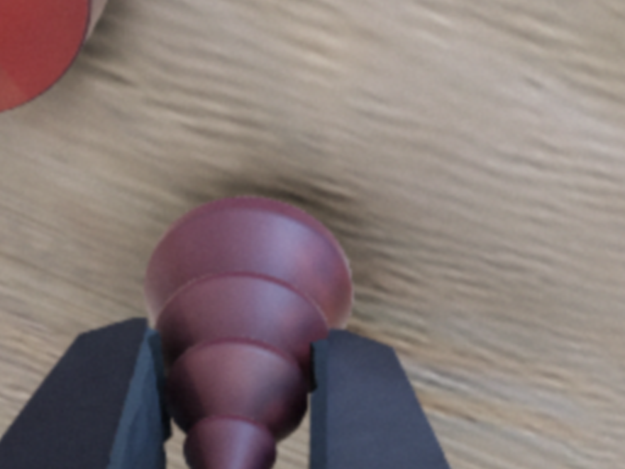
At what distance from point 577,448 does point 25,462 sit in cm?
12.6

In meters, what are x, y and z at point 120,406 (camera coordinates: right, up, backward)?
(-0.024, -0.022, -0.124)

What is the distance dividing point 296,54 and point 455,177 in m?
0.035

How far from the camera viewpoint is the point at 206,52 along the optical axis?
15.5 centimetres

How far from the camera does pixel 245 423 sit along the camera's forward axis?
12.9cm

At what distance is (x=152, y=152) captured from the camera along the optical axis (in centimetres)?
16.6

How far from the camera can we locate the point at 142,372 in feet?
0.430

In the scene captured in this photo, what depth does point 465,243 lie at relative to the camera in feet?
0.571

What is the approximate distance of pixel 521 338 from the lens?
0.186m

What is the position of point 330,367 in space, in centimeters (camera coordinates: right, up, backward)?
(0.3, -1.8, -13.4)

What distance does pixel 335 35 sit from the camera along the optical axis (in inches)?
6.01

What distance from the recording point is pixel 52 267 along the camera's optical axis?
7.09 inches
